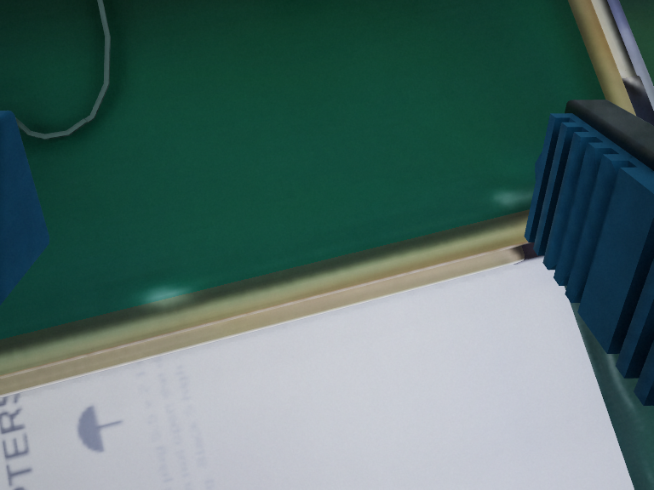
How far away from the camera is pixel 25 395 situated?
288 millimetres

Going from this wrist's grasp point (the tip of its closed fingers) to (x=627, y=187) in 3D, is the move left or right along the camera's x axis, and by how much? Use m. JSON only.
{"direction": "right", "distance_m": 0.038}

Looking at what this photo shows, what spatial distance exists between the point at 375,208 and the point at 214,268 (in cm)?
7.3

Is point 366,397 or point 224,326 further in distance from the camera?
point 366,397

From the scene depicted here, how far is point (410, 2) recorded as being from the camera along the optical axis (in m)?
0.261

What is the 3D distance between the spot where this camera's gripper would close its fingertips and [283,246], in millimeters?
148

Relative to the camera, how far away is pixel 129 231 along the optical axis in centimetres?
22.6

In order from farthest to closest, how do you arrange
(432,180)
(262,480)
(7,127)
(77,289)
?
(262,480)
(432,180)
(77,289)
(7,127)

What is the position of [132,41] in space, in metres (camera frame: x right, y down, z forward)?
(-0.086, -0.090, 0.243)

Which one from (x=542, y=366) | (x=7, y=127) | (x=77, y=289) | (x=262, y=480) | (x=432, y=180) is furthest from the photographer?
(x=542, y=366)

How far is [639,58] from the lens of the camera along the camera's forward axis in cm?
31.1

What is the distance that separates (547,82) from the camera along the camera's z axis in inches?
10.24

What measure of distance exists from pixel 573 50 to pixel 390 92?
3.69 inches

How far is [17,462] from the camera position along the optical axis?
0.281 m

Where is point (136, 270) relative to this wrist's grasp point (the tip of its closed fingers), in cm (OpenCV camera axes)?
(-7.1, 2.1, 13.9)

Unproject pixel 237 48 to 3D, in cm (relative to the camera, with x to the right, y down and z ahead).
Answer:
(-4.0, -8.8, 24.7)

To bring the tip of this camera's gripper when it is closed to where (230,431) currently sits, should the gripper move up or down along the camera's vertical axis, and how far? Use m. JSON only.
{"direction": "down", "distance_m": 0.110}

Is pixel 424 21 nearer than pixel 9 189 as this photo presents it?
No

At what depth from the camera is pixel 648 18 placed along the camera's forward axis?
0.395 metres

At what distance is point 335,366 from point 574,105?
0.811 ft

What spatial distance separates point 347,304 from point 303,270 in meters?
0.027

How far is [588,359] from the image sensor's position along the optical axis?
1.059 feet

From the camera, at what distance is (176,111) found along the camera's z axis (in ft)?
0.783

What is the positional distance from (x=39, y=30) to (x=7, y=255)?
0.207m

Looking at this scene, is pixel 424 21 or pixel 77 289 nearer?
pixel 77 289

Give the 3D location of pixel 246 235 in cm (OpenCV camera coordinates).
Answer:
(-3.4, -0.4, 23.0)

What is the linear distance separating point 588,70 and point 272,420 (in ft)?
0.781
